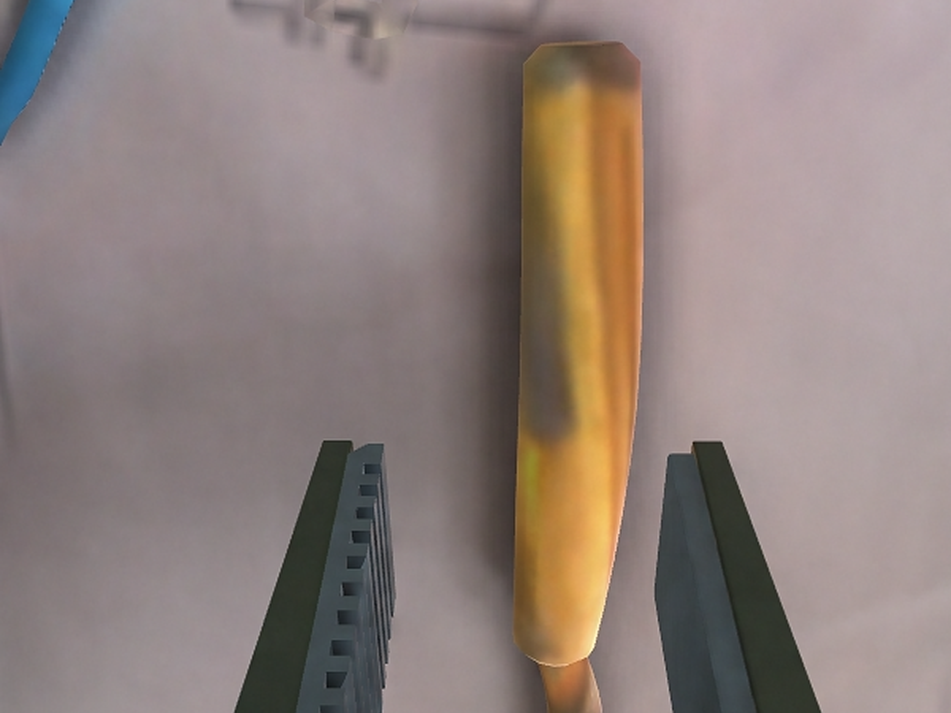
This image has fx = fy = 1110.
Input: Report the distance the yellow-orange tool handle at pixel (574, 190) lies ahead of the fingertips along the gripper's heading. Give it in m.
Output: 0.035
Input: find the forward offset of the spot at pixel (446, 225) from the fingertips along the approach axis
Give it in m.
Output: 0.055
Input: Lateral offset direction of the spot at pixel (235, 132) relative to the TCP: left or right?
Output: left
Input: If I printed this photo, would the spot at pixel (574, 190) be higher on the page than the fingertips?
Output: yes
